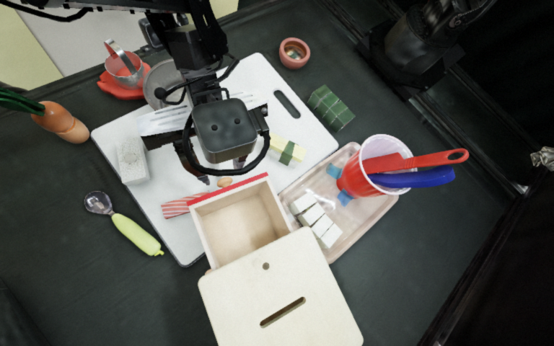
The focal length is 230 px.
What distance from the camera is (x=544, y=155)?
0.57 m

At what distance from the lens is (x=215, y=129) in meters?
0.19

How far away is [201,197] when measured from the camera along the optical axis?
29.5 centimetres

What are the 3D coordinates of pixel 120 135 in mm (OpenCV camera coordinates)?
(-267, -63, 387)

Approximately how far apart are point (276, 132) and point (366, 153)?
173 mm

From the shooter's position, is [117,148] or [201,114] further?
[117,148]

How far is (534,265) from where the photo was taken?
39.0 cm

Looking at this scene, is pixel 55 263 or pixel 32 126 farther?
pixel 32 126

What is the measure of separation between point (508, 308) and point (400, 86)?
0.46 metres

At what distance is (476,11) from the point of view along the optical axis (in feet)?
1.36

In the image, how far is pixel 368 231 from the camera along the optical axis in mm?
433

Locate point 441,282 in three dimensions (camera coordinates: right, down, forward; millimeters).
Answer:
(311, 207, 431)

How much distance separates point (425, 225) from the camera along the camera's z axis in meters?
0.46

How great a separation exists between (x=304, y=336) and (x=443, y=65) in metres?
0.68

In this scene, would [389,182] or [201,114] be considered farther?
[389,182]

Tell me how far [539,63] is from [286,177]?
61.9cm

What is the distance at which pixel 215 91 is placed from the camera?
8.21 inches
